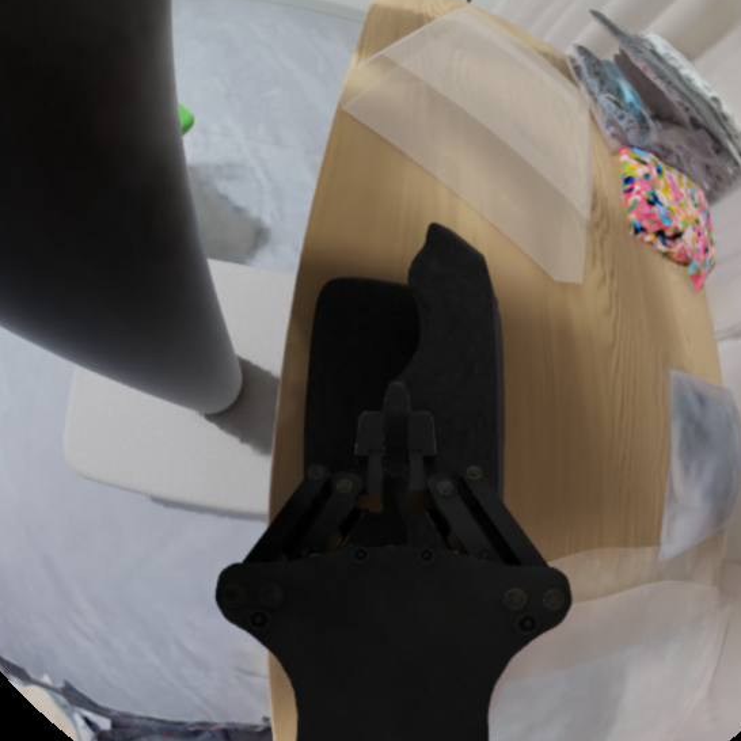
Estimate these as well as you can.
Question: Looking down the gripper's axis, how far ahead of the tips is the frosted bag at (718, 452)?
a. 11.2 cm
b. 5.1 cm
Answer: b. 5.1 cm

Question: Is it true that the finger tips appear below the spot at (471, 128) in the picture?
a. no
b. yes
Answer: b. yes

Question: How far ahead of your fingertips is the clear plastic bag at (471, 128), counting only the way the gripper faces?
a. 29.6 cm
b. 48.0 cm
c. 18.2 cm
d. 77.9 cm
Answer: a. 29.6 cm

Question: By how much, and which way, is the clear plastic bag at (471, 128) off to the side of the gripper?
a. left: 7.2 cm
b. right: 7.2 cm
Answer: b. right: 7.2 cm

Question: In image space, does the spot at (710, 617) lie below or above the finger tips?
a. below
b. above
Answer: a. below

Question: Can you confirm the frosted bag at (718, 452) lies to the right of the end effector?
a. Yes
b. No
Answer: a. Yes

